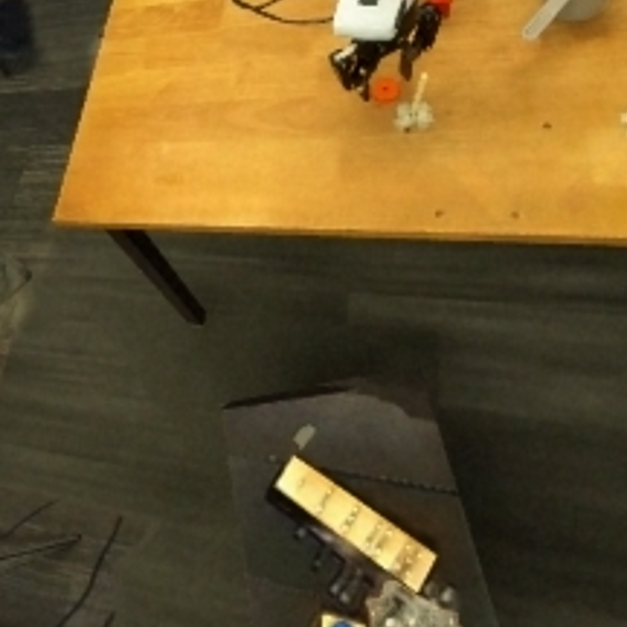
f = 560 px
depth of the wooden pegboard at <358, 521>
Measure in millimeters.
886 mm.

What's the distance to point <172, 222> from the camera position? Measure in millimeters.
788 mm.

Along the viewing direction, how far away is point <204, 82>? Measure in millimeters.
862 mm.

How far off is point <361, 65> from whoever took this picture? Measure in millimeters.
752 mm.

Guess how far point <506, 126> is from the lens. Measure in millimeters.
800 mm.

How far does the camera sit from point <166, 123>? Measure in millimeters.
843 mm.

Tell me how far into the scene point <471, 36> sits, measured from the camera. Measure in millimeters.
848 mm.

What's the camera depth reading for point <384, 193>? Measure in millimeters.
782 mm.

